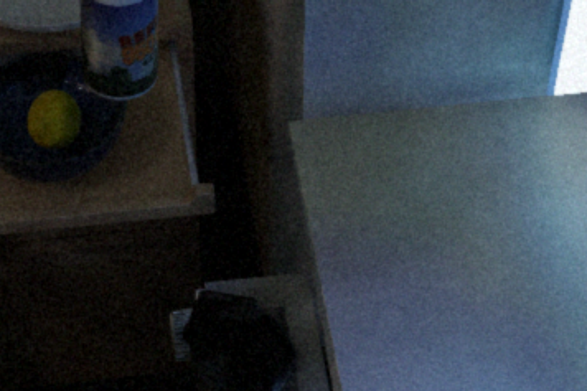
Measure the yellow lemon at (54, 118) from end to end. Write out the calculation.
Physical span ≈ 7.4 cm
Edge pixels: (54, 89), (54, 150)
Span in pixels = 150 − 89 = 61 px
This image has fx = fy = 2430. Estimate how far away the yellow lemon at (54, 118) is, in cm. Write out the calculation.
Depth = focal length × physical span / span in pixels = 2430 × 7.4 / 61 = 294.8 cm
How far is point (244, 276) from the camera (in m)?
3.724
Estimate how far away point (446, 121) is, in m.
2.826
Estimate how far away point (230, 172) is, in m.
3.863
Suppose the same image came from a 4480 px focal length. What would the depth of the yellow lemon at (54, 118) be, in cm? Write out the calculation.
Depth = focal length × physical span / span in pixels = 4480 × 7.4 / 61 = 543.5 cm
